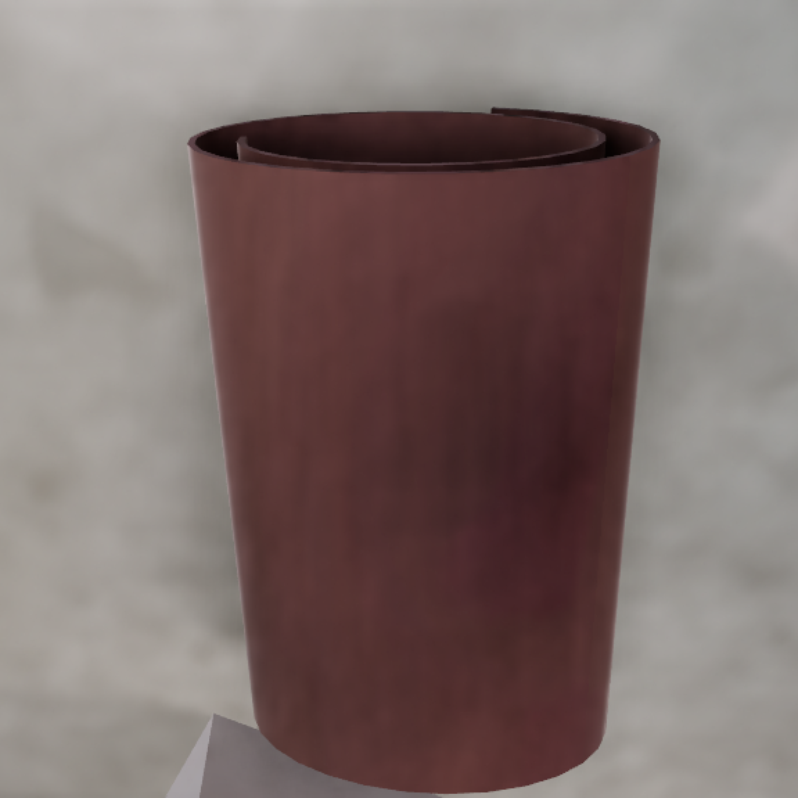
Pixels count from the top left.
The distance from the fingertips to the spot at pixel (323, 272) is 2 inches.
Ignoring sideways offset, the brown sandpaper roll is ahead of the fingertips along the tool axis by 1 inch.
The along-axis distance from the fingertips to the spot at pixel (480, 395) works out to 1 inch.
